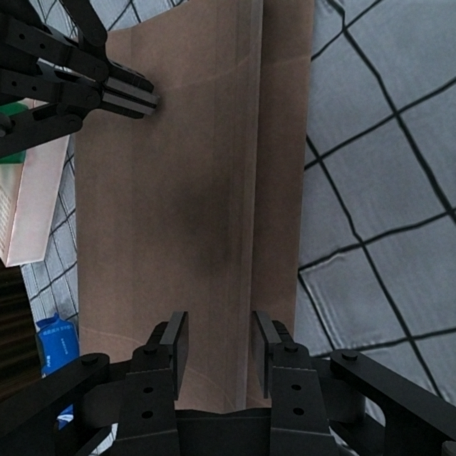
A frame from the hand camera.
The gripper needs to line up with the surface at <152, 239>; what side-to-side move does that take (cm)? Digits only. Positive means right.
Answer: -5.2
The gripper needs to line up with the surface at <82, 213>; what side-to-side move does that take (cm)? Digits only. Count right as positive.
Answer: -11.9
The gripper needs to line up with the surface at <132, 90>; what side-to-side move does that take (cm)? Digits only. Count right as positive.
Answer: -5.6
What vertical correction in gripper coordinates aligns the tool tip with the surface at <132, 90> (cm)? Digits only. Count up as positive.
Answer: 13.4
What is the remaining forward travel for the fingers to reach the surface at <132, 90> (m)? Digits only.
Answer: 0.070
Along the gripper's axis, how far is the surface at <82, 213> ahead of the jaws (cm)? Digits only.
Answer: 13.3
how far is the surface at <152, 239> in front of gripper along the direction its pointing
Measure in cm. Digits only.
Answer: 9.9
